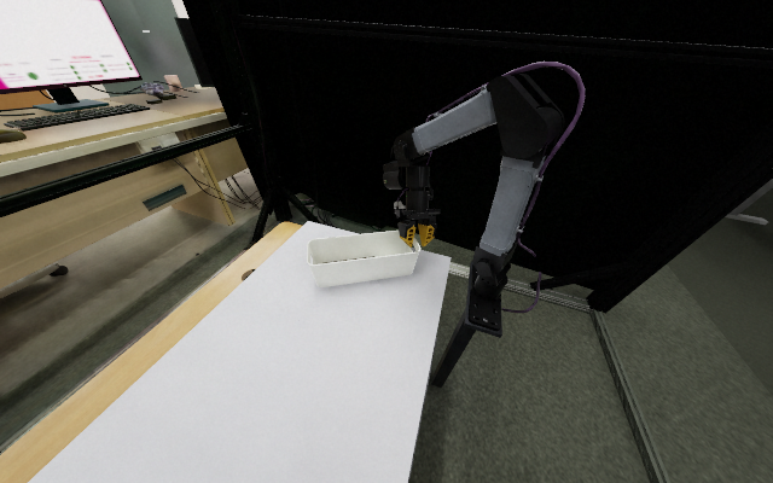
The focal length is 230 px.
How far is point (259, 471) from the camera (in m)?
0.34
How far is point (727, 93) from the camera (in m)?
0.78
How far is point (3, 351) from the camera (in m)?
1.00
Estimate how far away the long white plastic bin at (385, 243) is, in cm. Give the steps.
True size ≈ 12.5 cm
Opposite edges: (361, 234), (366, 281)
Apparent size = √((366 - 361)² + (281 - 234)²) = 47 px
Distance = focal length × true size / apparent size = 230 × 12.5 / 47 = 61.2 cm
